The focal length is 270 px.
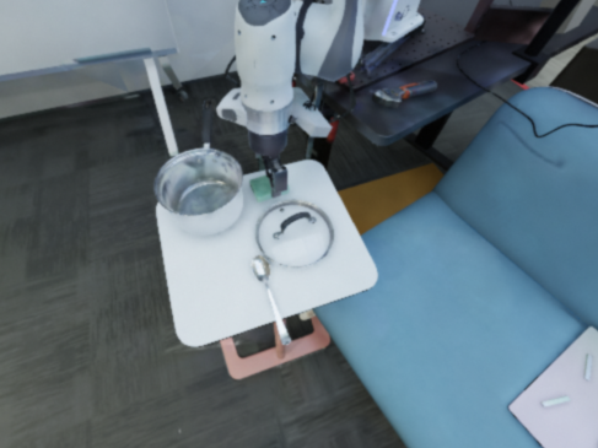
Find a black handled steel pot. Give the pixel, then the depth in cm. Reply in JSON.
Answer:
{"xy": [216, 198], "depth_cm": 62.2}

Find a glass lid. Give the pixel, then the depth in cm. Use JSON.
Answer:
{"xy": [290, 227], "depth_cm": 56.8}

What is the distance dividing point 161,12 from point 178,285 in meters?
1.26

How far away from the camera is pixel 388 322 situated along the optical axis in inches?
26.97

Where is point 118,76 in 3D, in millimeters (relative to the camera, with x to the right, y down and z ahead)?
(-1201, -970, 1691)

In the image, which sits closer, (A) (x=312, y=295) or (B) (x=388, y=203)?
(A) (x=312, y=295)

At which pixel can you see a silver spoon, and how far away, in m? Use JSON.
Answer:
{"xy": [260, 270], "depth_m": 0.541}

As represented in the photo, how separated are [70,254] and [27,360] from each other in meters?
0.44

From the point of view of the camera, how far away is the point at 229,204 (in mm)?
520

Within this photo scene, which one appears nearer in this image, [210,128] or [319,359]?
[210,128]

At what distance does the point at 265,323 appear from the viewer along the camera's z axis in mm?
492

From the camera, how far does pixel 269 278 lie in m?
0.54

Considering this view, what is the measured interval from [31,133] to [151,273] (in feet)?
4.35

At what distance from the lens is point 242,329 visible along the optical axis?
1.583 ft

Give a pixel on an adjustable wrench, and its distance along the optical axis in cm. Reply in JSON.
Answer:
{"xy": [392, 100], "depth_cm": 61.2}

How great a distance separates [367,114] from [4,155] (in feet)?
6.68

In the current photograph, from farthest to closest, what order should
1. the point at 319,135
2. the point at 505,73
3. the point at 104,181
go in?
the point at 104,181 > the point at 505,73 > the point at 319,135

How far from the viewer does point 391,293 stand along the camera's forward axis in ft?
2.37

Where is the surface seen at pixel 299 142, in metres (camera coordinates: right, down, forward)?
(-0.017, -0.482, 1.642)

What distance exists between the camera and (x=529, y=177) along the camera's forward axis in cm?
68.5

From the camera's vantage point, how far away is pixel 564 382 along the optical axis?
64.0 cm
